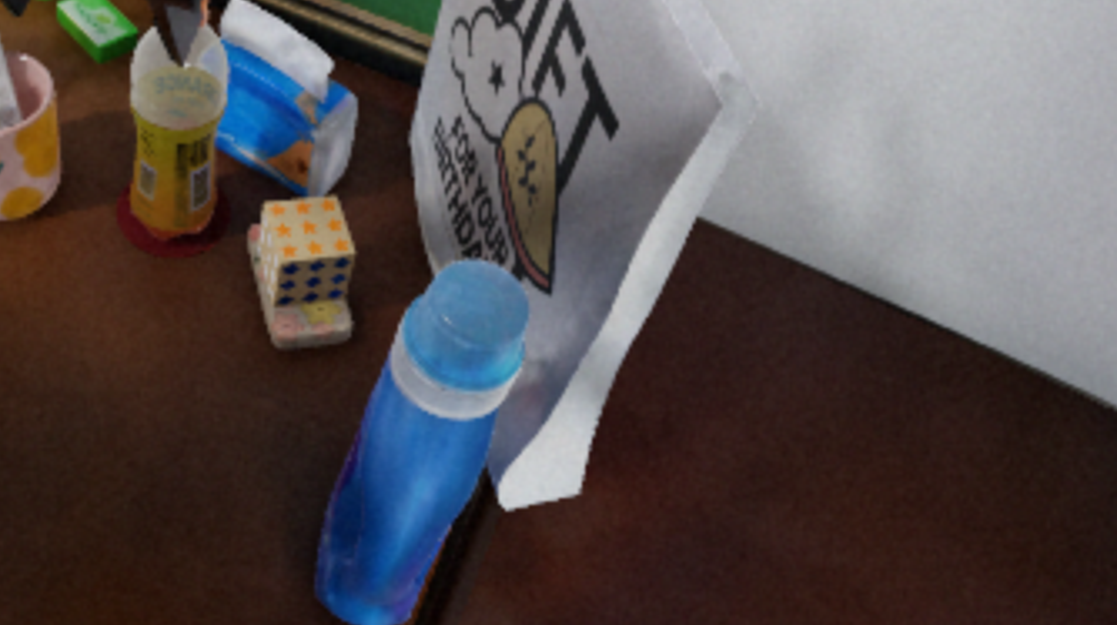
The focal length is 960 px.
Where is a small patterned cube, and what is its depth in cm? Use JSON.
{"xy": [292, 238], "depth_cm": 65.2}
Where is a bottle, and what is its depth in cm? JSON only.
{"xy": [162, 152], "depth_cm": 64.5}
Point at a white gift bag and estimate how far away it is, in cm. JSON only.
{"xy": [513, 152], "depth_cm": 62.4}
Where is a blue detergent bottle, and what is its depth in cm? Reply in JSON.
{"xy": [389, 516], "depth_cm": 45.2}
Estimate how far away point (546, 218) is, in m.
0.564
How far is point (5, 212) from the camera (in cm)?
67.6
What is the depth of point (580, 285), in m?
0.545
